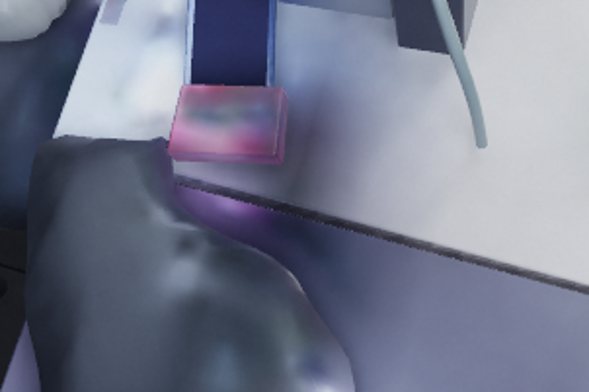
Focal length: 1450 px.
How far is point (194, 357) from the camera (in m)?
1.088
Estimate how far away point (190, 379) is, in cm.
108.1
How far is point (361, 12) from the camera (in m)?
1.217
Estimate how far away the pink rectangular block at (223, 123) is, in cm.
117.8
